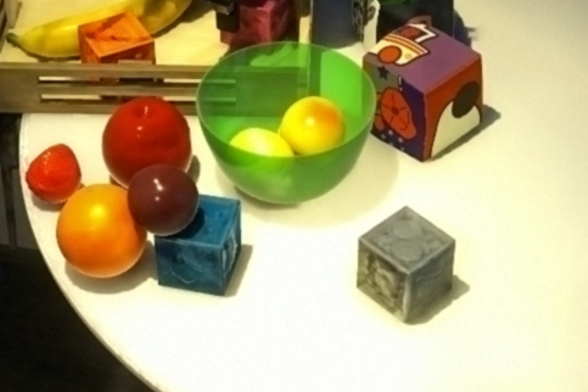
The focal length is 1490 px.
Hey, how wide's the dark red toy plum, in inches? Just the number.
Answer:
2.1
